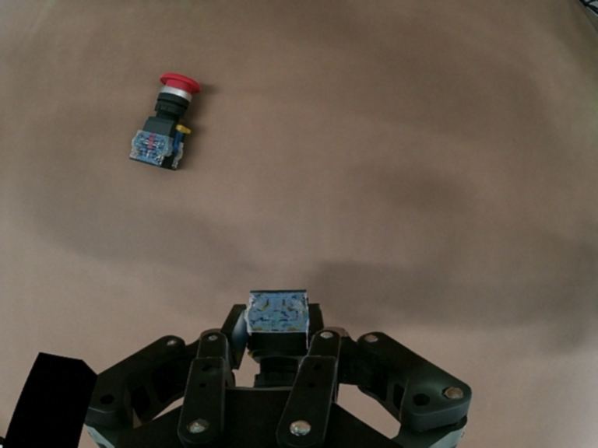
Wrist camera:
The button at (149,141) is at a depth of 19.5 centimeters.
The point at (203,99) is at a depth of 22.4 centimeters.
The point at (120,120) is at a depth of 22.4 centimeters.
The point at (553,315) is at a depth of 23.0 centimeters.
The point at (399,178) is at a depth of 22.6 centimeters.
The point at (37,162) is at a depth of 22.3 centimeters.
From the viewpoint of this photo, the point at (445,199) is 22.7 centimeters away.
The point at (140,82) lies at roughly 22.3 centimeters from the camera.
